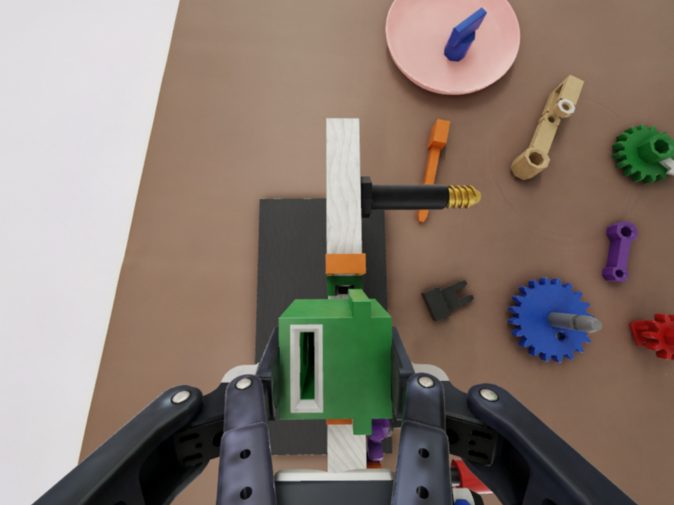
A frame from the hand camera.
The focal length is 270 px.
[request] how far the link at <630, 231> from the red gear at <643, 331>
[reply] 13.5 cm.
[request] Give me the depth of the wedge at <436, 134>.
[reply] 38.1 cm.
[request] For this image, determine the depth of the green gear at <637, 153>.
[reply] 39.3 cm.
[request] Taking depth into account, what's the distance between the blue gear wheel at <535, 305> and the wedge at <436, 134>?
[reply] 26.2 cm.
